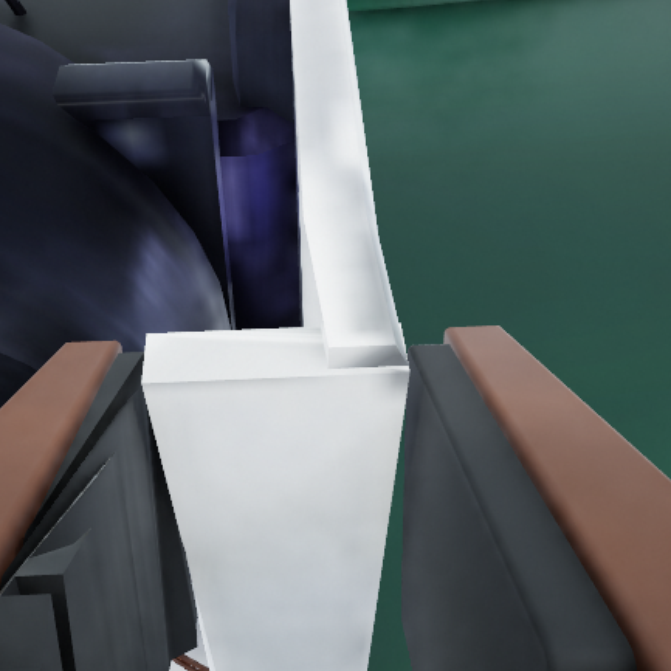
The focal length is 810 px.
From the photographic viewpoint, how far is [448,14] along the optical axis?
36.9 centimetres

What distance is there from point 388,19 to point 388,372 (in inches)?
13.50

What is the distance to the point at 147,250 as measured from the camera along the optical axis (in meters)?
0.084

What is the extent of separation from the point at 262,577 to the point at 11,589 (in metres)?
0.041

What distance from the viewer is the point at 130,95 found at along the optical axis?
8.4 cm

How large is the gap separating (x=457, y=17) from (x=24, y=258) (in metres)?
0.336

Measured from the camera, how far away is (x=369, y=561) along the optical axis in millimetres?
69

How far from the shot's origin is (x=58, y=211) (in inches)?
2.93

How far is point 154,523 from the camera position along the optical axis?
0.193 feet

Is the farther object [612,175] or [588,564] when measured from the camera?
[612,175]

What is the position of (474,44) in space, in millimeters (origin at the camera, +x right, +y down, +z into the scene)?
(57, -119, 351)

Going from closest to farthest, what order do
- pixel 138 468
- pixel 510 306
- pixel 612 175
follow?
1. pixel 138 468
2. pixel 510 306
3. pixel 612 175

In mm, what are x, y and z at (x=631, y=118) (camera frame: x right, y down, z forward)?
(108, -78, 313)

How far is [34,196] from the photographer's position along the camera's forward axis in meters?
0.073

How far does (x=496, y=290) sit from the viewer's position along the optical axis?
24.5 centimetres

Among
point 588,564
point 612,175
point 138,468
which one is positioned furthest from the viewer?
point 612,175

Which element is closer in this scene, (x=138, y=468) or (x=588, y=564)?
(x=588, y=564)

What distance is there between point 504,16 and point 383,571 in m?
0.276

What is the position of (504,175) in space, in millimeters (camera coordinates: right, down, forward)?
(57, -53, 286)

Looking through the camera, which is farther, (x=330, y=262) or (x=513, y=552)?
(x=330, y=262)

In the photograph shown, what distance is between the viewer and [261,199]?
0.332ft

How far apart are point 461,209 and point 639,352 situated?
7.6cm

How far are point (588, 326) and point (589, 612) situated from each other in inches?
8.44
